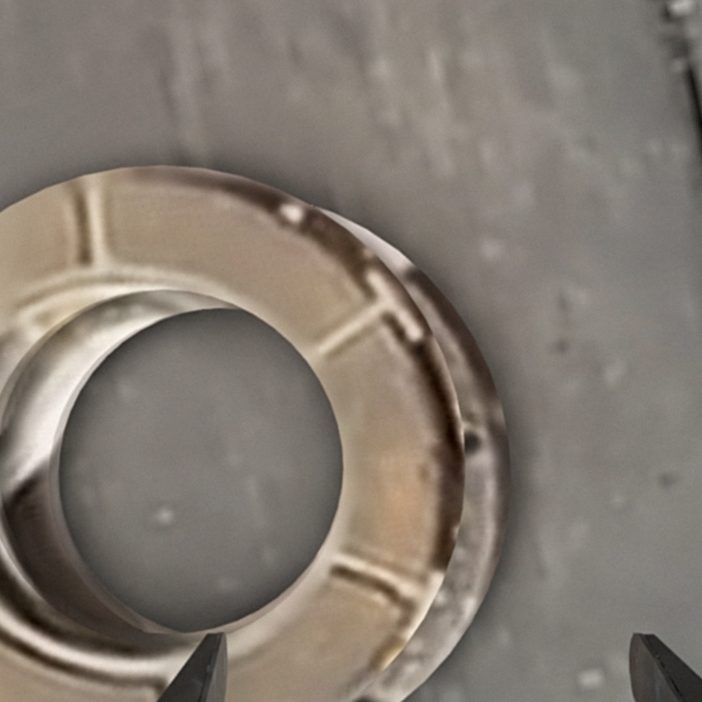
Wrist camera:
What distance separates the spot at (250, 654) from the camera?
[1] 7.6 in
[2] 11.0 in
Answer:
1
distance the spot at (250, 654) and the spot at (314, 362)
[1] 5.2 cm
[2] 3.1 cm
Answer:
1
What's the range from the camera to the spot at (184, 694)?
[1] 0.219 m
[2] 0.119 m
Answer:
2
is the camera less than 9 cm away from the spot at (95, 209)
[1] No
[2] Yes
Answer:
1
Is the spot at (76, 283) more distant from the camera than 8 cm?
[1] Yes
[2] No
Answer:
1
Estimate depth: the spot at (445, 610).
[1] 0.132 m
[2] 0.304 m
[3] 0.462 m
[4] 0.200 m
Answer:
4
